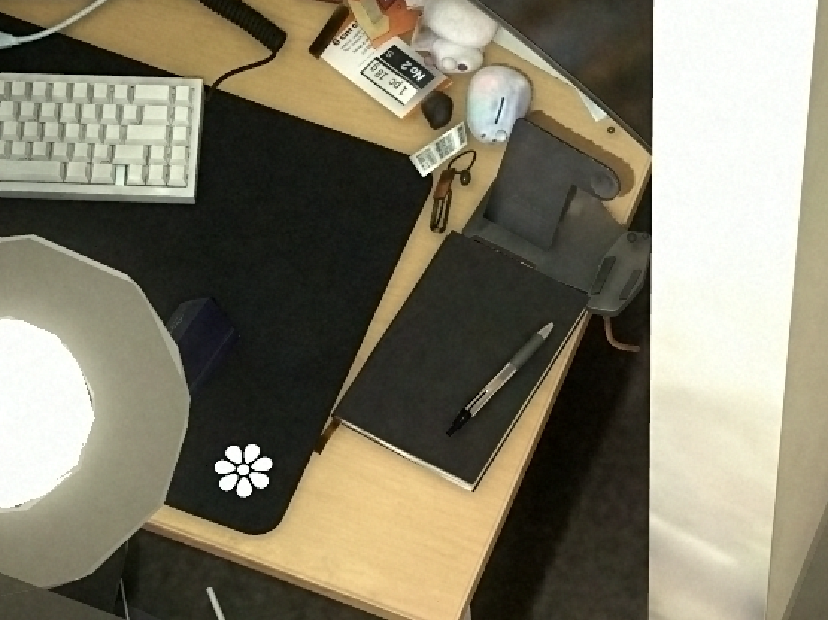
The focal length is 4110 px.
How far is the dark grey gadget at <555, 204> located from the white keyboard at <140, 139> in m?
Around 0.39 m, point to point.
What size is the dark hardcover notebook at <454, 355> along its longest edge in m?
It's about 0.22 m long.
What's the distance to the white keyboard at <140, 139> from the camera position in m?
That's 3.80 m.
